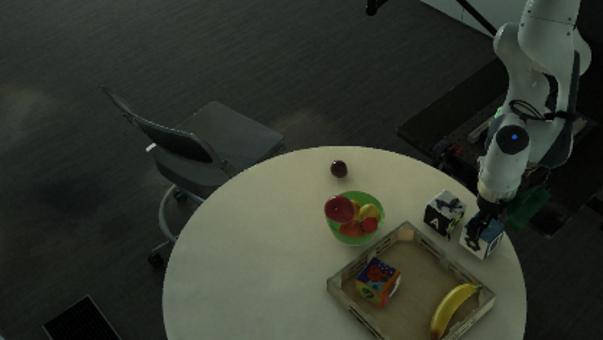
How far off is the banana @ column 446, row 308 from the surface at column 587, row 151?
[A] 1.74 m
[B] 0.84 m
Answer: B
Distance between the chair @ column 214, row 141 and the large red apple @ column 333, row 207 please
[A] 1.09 m
[B] 0.51 m
[C] 0.24 m
[D] 2.33 m
Answer: A
distance camera the banana @ column 446, row 308
[A] 6.74 m
[B] 3.09 m
[C] 1.42 m
Answer: C
